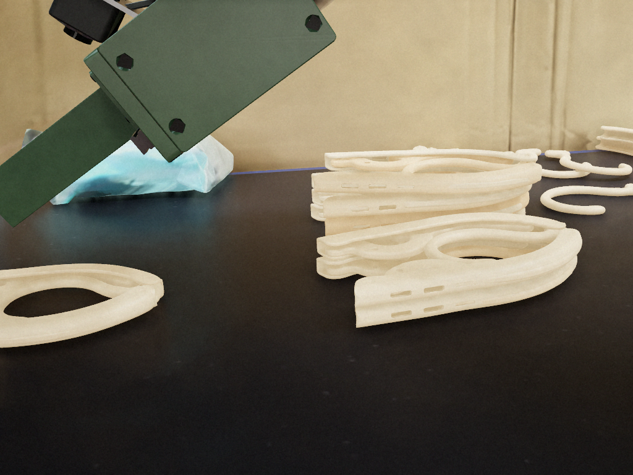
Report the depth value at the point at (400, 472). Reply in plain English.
The camera is 20.7 cm from the point at (400, 472).
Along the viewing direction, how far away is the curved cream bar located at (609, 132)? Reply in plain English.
Maybe 56.2 cm.
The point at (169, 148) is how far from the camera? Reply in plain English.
22.4 cm from the camera.
